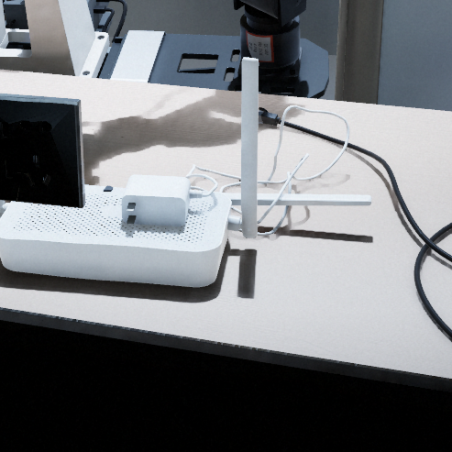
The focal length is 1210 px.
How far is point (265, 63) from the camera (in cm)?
158.2
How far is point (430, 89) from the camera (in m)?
2.790
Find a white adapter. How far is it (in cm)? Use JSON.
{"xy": [148, 207], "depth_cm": 104.2}
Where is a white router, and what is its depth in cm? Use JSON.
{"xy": [148, 253], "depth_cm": 101.3}
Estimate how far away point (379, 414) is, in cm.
91.6
